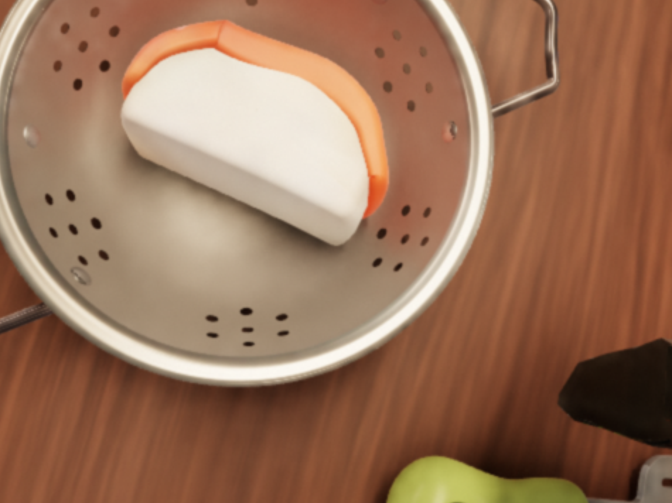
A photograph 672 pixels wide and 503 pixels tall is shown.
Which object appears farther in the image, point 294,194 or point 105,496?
point 105,496

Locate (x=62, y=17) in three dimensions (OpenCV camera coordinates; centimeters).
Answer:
(-5.4, -4.6, 13.1)

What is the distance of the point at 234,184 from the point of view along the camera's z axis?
13.8 cm

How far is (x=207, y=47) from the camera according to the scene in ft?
0.422

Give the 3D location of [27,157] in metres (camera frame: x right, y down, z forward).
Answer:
(-0.059, -0.018, 0.128)

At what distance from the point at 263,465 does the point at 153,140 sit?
0.078 metres

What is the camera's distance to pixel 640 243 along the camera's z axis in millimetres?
179

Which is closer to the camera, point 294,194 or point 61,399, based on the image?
point 294,194

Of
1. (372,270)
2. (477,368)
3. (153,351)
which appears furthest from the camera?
(477,368)

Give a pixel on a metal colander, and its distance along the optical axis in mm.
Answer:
[327, 12], 151 mm

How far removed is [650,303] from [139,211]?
0.129m

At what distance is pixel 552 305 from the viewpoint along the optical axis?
17.4 centimetres

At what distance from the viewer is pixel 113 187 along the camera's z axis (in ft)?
0.479

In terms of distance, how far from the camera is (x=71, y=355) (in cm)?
15.5

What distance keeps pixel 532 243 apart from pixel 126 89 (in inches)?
4.14

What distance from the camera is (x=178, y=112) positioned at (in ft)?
0.413

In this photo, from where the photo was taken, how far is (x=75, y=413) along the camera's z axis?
154 millimetres

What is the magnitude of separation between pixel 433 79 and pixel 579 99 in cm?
5.8
